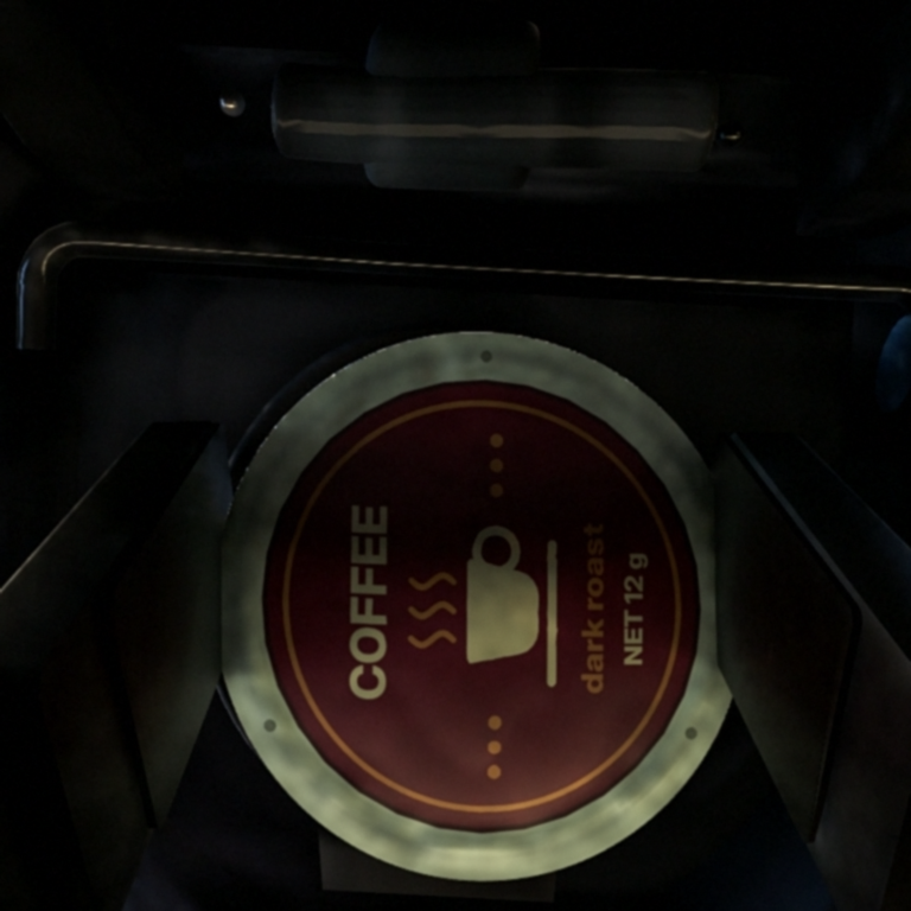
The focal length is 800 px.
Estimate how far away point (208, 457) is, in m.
0.070
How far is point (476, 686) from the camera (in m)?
0.074
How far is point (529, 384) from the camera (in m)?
0.076
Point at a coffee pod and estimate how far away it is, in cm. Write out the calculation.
Position in the image: (407, 601)
Endpoints: (448, 333), (493, 879)
Span in the image = sqrt((493 - 448)^2 + (879 - 333)^2) = 548 px
Physical span: about 5.1 cm
Depth = focal length * physical span / span in the image = 800 * 5.1 / 548 = 7.4 cm
